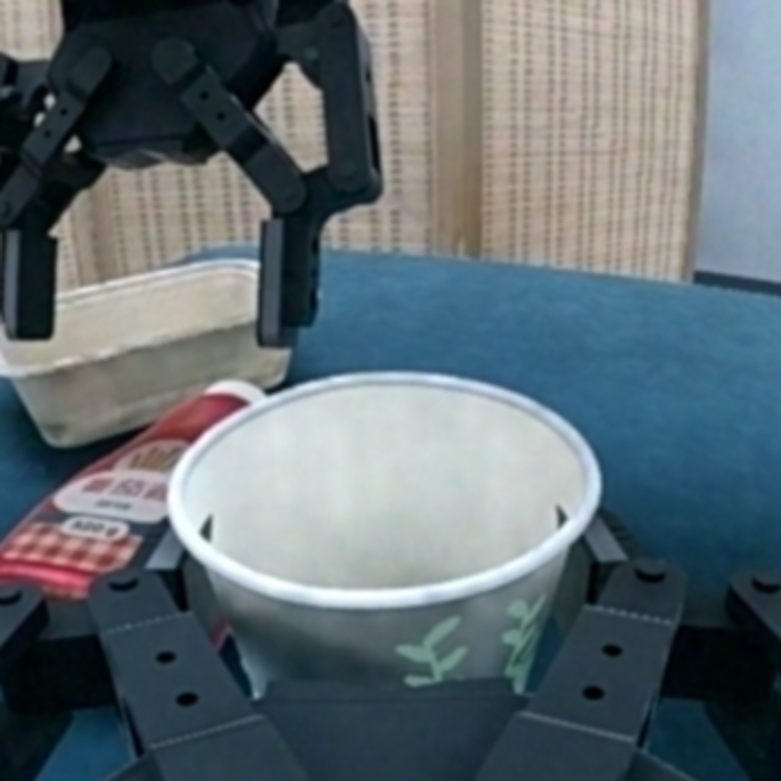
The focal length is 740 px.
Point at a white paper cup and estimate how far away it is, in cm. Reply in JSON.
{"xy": [353, 504], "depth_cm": 16.9}
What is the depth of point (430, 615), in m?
0.103
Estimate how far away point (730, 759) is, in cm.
17.3
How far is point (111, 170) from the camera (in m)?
0.895
